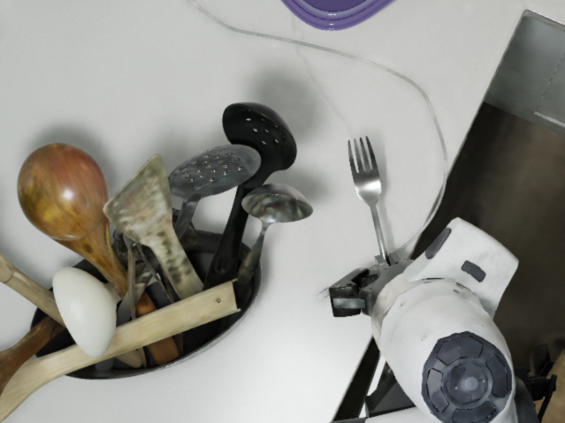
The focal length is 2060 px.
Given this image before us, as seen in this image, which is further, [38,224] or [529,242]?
[529,242]

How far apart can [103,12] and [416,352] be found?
23.47 inches

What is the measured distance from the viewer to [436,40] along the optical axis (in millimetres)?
1955

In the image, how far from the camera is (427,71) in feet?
6.407

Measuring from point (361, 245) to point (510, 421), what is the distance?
1.371ft

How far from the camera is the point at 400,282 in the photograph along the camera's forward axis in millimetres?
1660

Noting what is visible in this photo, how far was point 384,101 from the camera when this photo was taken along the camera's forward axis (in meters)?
1.953

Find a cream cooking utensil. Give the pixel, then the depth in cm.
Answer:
(92, 309), 176.7 cm

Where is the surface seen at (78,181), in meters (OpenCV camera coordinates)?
(-0.172, -0.025, 1.741)

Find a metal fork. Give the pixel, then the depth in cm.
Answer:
(370, 194), 187.6 cm

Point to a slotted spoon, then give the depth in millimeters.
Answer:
[240, 176], 1732 millimeters

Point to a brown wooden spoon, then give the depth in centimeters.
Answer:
(54,181), 173.9 centimeters

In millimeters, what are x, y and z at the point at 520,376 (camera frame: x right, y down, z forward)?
(198, 137, 1714)

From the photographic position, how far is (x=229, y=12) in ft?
6.457

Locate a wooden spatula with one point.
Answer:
(142,205)

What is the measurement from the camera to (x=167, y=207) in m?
1.709

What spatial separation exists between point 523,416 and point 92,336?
0.399 metres

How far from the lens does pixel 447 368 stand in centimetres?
151.8

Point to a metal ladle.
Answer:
(286, 202)

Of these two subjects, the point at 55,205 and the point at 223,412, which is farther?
the point at 223,412

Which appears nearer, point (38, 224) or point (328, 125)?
point (38, 224)

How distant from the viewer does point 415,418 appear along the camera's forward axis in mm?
1592

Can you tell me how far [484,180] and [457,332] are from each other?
4.408ft
